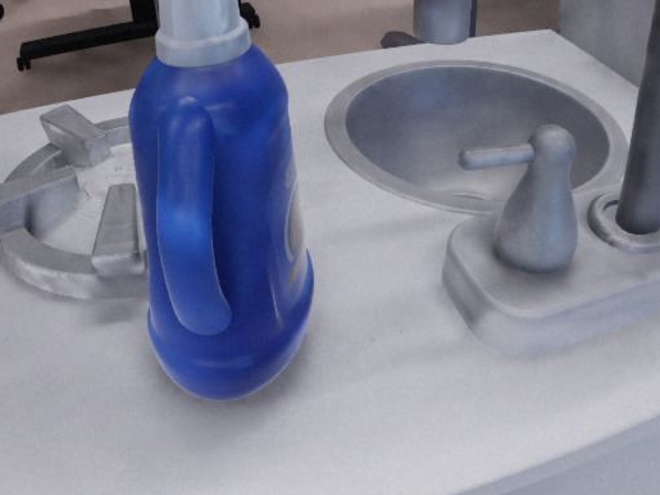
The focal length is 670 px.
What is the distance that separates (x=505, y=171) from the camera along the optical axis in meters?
0.408

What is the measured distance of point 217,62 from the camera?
0.162 meters

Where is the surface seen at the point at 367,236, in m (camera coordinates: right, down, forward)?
(0.015, -0.004, 0.276)

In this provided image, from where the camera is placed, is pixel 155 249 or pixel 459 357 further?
pixel 459 357

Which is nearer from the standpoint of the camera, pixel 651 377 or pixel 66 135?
pixel 651 377

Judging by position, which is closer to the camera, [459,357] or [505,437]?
[505,437]

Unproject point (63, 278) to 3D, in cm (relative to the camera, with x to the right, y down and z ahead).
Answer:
(-10.1, 1.3, 24.2)

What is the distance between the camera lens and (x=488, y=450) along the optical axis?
0.195 m

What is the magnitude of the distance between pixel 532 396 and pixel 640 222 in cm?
8.1

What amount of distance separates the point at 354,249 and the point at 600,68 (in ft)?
0.809

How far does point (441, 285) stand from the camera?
0.830 feet

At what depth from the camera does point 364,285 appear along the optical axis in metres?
0.253

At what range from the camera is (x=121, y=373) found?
21.8 cm

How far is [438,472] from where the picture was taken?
190 millimetres

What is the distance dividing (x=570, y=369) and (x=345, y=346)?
7.9 centimetres

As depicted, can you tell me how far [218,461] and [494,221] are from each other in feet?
0.444

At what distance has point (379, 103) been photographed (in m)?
0.397

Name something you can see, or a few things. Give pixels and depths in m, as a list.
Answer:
- tap handle (545,246): 0.220 m
- blue detergent bottle (208,160): 0.159 m
